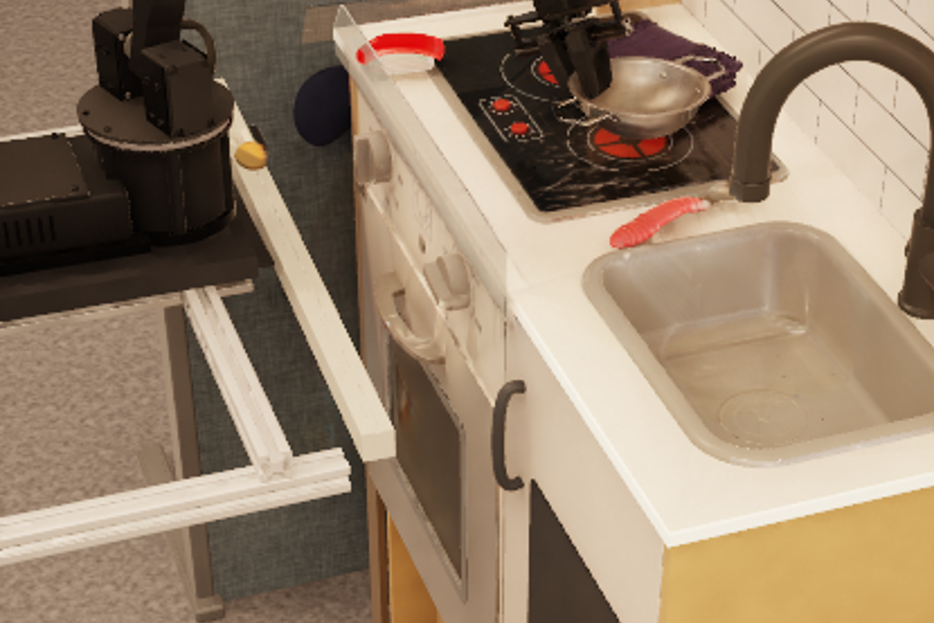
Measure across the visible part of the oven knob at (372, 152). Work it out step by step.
Physical size ≈ 4.1 cm
Edges: (372, 131), (372, 184)
Size in pixels = 184 - 131 = 53 px
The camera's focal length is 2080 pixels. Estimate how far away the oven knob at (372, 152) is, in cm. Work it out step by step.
Distance from the camera = focal length * physical size / size in pixels = 2080 * 4.1 / 53 = 160.9 cm
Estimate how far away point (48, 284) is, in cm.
130.3
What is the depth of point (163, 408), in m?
2.313
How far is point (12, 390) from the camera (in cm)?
233.1
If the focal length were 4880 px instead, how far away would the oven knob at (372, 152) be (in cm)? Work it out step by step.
Distance from the camera = focal length * physical size / size in pixels = 4880 * 4.1 / 53 = 377.5 cm
